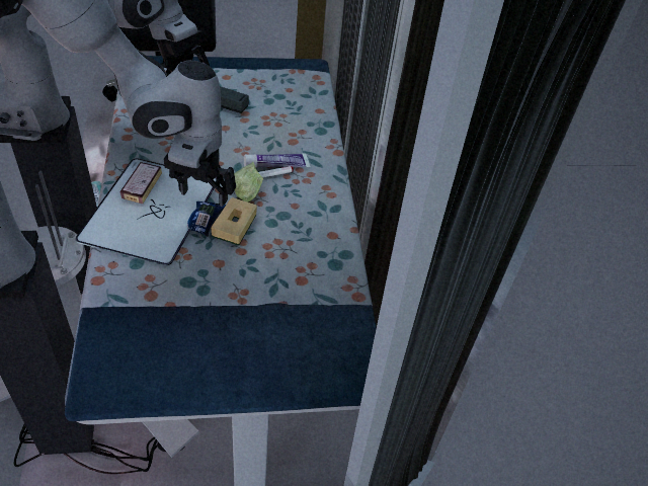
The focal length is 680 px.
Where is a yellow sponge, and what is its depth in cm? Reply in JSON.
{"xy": [227, 226], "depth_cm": 154.0}
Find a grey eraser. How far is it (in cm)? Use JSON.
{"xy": [228, 101], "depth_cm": 185.4}
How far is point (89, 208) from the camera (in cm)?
201.1
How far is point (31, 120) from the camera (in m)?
1.696
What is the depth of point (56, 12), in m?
1.044
